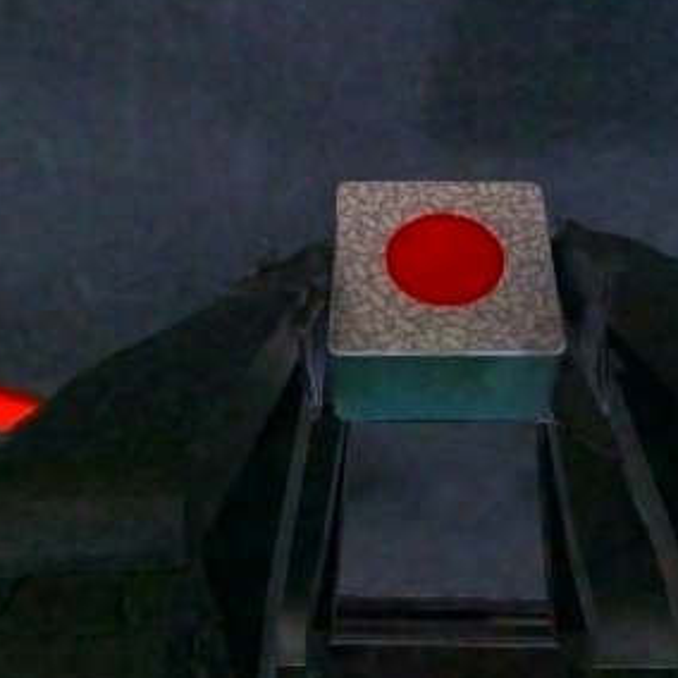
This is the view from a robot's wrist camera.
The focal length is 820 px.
**The teal block at column 409, row 318 — depth?
[A] 12.9 centimeters
[B] 6.1 centimeters
[C] 27.0 centimeters**
A

**gripper aperture needed for the teal block at column 409, row 318?
[A] 1.2 centimeters
[B] 2.1 centimeters
[C] 3.6 centimeters**
C

